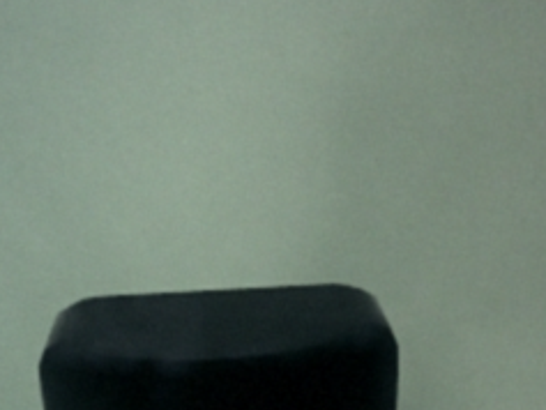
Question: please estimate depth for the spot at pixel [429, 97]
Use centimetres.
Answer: approx. 16.7 cm

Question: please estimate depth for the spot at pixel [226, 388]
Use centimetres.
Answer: approx. 6.7 cm

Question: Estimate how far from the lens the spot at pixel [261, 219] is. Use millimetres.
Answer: approx. 163 mm

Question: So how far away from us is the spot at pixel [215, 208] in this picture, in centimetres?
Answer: approx. 16.2 cm

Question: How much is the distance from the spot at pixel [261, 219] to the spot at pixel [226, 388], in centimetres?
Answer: approx. 9.7 cm

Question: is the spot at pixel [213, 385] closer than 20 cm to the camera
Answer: yes

